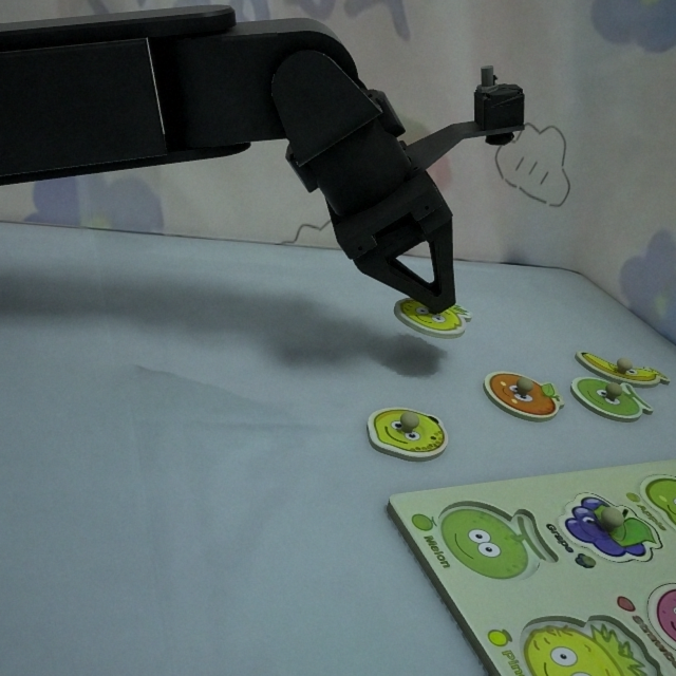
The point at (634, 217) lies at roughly 702mm from the camera.
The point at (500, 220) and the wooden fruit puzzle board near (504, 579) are 457mm apart.
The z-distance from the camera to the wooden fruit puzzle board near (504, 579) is 352mm.
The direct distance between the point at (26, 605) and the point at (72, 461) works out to 90mm.
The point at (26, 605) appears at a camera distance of 289mm.
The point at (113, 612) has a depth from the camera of 294mm.
